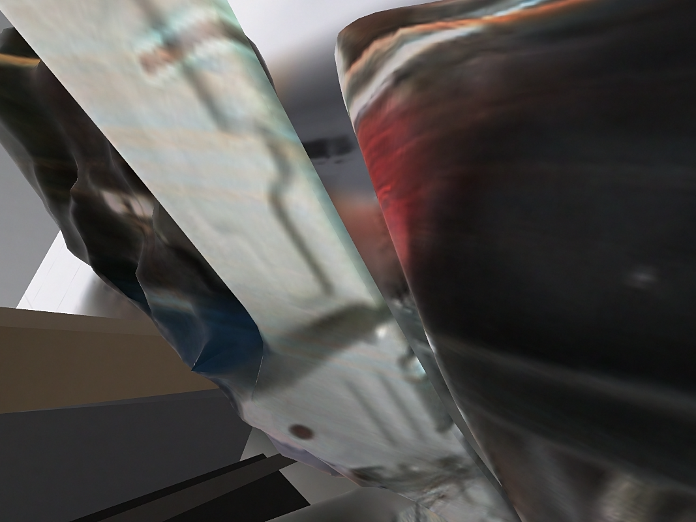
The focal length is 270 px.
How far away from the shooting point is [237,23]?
0.07m

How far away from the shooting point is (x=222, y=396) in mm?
366

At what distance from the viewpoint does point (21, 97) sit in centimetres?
13.5

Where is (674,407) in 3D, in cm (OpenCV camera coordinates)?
(9.0, 4.0, 6.6)

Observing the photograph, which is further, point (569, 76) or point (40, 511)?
point (40, 511)

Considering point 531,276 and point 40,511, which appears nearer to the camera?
point 531,276

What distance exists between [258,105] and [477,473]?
19.7cm

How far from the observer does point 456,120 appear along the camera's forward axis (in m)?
0.07

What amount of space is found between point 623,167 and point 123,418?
0.42m

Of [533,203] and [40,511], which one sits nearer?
[533,203]

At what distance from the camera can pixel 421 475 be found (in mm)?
156

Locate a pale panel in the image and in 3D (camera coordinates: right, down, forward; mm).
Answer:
(145,72), at (-53, -51, 76)

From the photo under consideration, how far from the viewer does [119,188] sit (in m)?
0.14

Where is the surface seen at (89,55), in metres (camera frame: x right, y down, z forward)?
(-0.069, -0.056, 0.079)

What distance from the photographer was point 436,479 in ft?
0.51

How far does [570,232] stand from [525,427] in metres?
0.08

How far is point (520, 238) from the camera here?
0.08 metres

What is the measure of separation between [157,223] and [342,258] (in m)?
0.08
